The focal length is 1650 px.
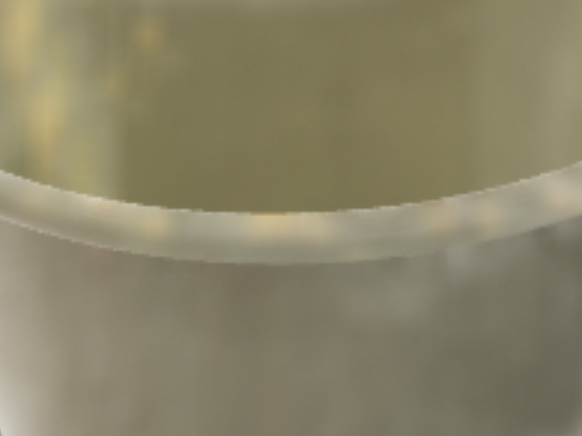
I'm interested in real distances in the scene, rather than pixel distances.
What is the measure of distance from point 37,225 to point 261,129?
3.45 inches

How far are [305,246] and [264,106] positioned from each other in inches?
3.59

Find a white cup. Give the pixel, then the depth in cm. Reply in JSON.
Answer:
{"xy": [347, 168], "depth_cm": 21.3}

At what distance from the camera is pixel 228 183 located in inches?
8.33

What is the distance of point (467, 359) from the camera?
13.2 cm

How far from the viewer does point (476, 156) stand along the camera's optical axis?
0.206 m

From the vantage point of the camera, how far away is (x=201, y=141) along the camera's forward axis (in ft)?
0.680

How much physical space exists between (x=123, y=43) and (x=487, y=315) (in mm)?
80

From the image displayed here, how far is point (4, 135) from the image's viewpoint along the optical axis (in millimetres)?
185

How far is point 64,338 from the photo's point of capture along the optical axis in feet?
0.447

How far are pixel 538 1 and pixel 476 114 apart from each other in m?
0.018

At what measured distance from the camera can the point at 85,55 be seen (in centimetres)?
19.3

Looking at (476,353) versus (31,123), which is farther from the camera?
(31,123)

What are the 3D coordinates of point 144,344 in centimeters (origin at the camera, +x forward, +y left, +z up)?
(13.2, 1.2, -1.0)

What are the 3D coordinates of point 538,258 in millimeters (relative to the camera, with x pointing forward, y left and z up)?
(126, -18, -3)

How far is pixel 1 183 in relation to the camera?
12.4 centimetres
